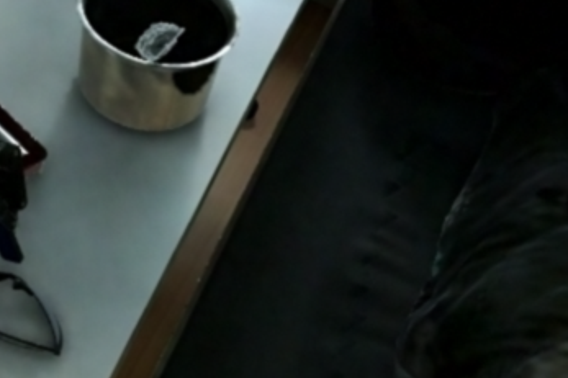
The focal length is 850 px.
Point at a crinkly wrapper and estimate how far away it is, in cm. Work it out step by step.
Location: (156, 41)
Opposite edges: (143, 57), (171, 24)
Size in pixels = sqrt((171 - 143)^2 + (57 - 24)^2) = 43 px
Real size ≈ 4.1 cm
Depth = focal length * real size / size in pixels = 850 * 4.1 / 43 = 81.0 cm
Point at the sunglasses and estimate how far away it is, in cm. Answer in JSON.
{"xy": [22, 283], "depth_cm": 73.0}
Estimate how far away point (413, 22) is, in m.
1.252
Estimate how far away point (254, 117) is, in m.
2.014
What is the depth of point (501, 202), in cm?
109.6
